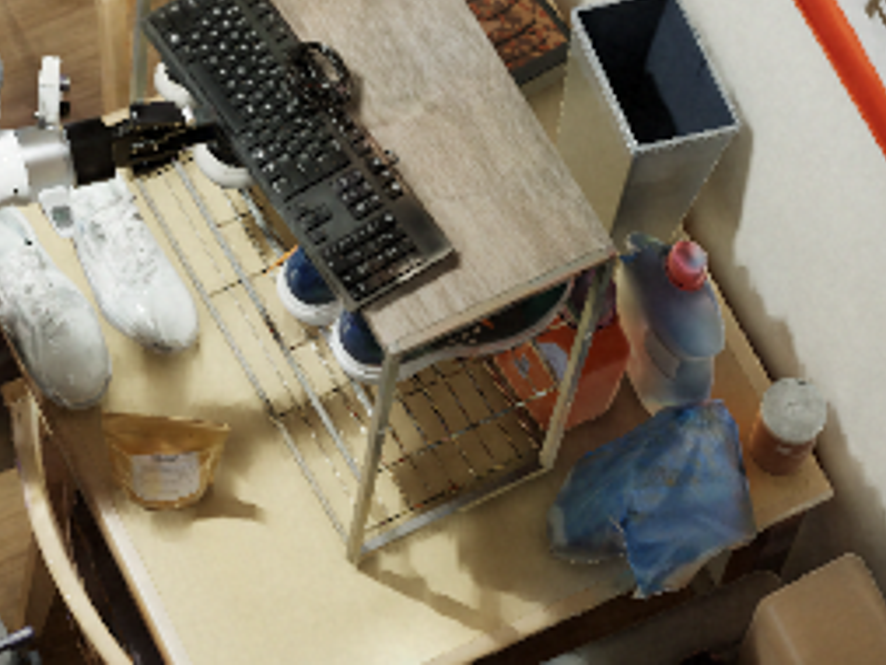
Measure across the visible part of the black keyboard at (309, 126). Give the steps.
True size: about 14.9 cm
Edges: (249, 171), (350, 97)
Size in pixels = sqrt((350 - 249)^2 + (171 - 97)^2) = 125 px
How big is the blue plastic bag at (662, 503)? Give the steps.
True size: about 25.6 cm
Edges: (570, 559), (742, 455)
Size in pixels = sqrt((742 - 570)^2 + (559 - 455)^2) = 201 px
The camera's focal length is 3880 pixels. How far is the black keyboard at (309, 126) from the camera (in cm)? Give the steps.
Depth = focal length * true size / size in pixels = 3880 * 14.9 / 125 = 462.5 cm
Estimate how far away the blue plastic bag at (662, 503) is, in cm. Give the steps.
Depth = focal length * true size / size in pixels = 3880 * 25.6 / 201 = 494.2 cm
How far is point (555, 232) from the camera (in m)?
4.48
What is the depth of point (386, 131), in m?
4.51
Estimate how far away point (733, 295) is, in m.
5.21
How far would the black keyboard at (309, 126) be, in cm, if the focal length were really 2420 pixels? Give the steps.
Depth = focal length * true size / size in pixels = 2420 * 14.9 / 125 = 288.5 cm
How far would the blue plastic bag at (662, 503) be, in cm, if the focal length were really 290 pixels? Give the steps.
Depth = focal length * true size / size in pixels = 290 * 25.6 / 201 = 36.9 cm
